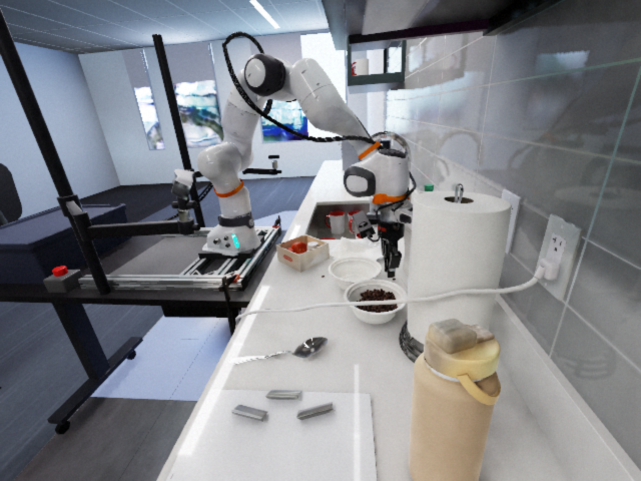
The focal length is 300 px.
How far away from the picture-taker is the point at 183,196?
2.043 feet

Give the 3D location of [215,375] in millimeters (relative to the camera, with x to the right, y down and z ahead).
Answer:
(-214, 276, 619)

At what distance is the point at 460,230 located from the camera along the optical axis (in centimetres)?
48.3

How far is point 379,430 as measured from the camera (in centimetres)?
49.1

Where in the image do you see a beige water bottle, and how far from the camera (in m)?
(445, 412), 0.331 m

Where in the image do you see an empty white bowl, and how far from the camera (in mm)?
(353, 272), 950 mm

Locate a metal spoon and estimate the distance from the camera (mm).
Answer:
(305, 347), 673 mm

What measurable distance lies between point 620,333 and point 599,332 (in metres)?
0.031

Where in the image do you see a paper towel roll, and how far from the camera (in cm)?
[461, 242], 48.8 cm

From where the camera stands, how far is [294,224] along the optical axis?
141.7 cm

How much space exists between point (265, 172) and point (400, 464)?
4.397ft

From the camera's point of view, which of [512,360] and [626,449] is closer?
[626,449]

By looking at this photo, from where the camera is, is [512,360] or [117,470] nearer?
[512,360]

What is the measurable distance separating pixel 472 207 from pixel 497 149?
24.1cm

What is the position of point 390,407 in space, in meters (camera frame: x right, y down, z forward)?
(0.121, 0.291, 0.527)

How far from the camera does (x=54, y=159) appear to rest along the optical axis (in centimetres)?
85.3

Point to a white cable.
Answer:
[551, 270]

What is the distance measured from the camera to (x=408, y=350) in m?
0.626

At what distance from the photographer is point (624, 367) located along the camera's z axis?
34.3 centimetres

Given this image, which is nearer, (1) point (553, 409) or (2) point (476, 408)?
(2) point (476, 408)

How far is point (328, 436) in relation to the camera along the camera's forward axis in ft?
1.584

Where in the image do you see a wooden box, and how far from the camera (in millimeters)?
(296, 265), 993 millimeters

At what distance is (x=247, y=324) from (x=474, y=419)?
560 mm
